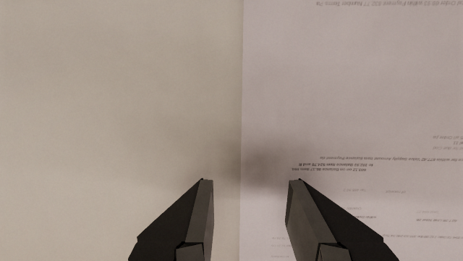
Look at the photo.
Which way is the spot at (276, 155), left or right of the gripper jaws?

right

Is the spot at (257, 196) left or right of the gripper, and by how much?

right by 6 mm

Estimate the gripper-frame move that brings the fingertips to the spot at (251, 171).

right by 2 mm, up by 9 mm, forward by 15 mm

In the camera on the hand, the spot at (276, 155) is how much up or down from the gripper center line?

up by 19 mm

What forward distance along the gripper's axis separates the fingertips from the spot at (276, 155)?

roughly 14 mm

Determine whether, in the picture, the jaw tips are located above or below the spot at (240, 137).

below

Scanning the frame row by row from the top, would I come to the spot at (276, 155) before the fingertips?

yes

